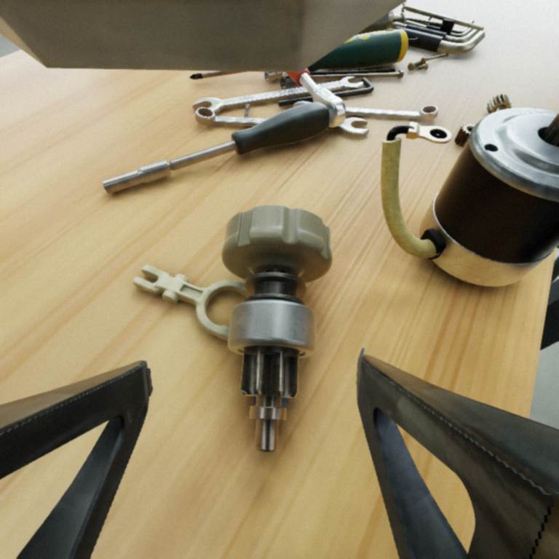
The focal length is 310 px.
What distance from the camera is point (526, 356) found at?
17.3 centimetres

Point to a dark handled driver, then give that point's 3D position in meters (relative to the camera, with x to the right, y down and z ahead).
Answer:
[277,132], at (-0.002, -0.123, 0.258)

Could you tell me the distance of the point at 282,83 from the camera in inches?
13.07

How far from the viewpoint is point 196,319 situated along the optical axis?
0.184 metres

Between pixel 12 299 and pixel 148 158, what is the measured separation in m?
0.149

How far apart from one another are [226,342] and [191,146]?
0.191 meters

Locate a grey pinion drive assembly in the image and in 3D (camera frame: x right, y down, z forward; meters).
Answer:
(284,321), at (0.002, 0.018, 0.135)

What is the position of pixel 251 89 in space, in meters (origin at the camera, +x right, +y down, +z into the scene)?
(-0.030, -0.204, 0.335)

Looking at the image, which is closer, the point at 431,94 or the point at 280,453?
the point at 280,453

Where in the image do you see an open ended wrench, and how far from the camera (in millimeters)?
(228, 102), 309 millimeters

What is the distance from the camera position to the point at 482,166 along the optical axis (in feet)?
0.477

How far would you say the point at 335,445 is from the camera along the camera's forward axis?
0.148m

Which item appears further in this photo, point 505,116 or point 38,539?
point 505,116

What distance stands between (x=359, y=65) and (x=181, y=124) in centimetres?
21.3

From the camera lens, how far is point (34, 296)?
192mm

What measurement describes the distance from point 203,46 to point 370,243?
0.210 m

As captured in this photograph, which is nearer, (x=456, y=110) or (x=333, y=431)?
(x=333, y=431)

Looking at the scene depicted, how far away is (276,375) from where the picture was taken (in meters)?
0.135

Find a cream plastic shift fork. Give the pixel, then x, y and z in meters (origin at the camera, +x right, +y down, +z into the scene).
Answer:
[167,284], at (-0.067, 0.003, 0.186)

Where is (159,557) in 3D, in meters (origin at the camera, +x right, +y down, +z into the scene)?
(-0.048, 0.112, 0.125)

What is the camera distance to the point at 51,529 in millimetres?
70
